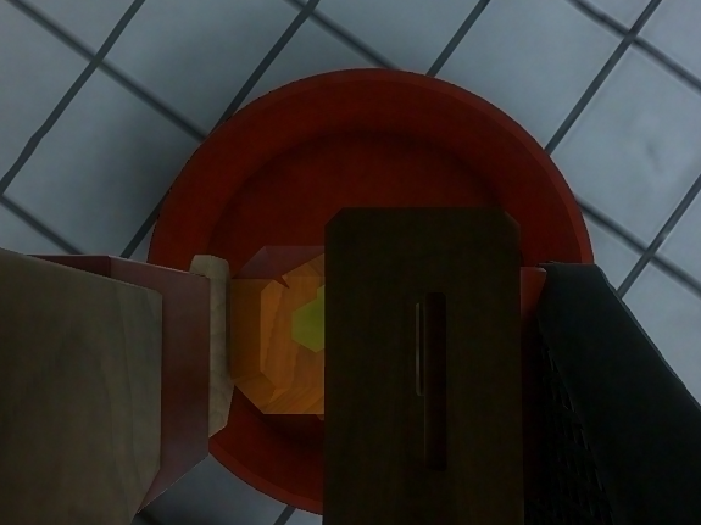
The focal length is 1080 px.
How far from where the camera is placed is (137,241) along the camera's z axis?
1.002 ft

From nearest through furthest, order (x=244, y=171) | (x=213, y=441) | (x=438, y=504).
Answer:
(x=438, y=504), (x=213, y=441), (x=244, y=171)

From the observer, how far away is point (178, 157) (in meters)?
0.31

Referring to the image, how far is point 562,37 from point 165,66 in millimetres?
114

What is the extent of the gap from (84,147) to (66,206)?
0.057 feet

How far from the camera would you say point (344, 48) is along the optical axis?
308 millimetres

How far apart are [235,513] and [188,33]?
13.6 cm

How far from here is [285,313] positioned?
186 millimetres

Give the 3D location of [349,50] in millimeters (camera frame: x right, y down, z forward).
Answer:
(0, -61, 308)

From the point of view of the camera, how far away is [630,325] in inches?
3.23

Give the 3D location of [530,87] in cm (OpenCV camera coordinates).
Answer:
(5.1, -5.0, 30.9)

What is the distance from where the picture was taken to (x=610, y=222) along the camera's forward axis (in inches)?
12.10

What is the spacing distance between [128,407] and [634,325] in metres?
0.04

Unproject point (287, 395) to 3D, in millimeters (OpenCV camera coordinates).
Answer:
(-11, 23, 188)

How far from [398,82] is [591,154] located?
0.07m

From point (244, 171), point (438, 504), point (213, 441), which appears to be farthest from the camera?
point (244, 171)

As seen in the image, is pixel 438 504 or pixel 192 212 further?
pixel 192 212

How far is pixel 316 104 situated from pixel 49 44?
88 mm

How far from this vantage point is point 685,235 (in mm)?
307

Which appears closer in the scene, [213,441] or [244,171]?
[213,441]

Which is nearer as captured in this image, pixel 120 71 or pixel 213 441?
pixel 213 441

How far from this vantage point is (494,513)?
0.082 ft

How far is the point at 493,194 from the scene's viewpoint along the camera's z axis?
301mm
